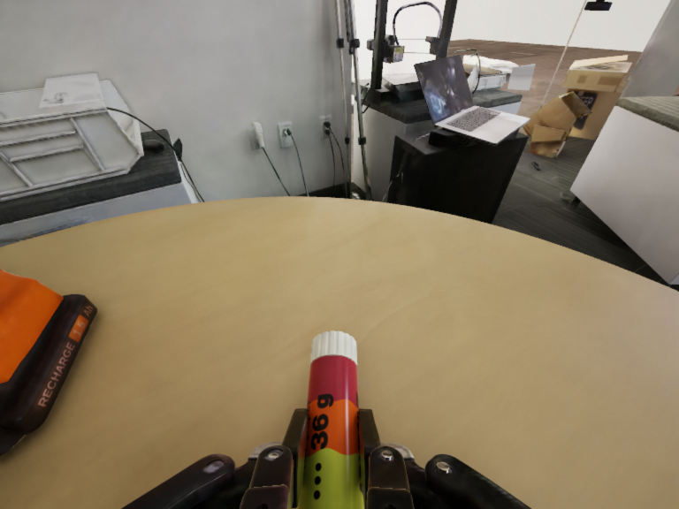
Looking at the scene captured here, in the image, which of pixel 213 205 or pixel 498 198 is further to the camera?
pixel 498 198

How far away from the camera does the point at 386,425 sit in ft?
0.585

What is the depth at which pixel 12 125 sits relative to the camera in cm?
66.2

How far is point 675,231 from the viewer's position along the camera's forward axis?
106.4 cm

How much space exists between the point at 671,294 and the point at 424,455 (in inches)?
10.96

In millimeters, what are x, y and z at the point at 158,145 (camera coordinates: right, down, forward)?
(-606, -366, 925)

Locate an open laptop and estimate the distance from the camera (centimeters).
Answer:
[476, 128], 104.8 centimeters

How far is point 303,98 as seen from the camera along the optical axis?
133.8 centimetres

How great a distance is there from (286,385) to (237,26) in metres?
1.362

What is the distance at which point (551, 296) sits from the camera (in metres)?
0.253

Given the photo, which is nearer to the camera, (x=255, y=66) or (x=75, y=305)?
(x=75, y=305)

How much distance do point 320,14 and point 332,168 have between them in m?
0.693

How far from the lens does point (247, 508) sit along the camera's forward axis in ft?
0.226

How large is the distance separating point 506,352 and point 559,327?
5.7 centimetres

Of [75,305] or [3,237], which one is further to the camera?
[3,237]

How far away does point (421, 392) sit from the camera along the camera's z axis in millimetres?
193

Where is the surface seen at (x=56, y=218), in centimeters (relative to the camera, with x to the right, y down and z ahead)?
(-76.0, -9.6, 74.0)

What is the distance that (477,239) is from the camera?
1.038 feet
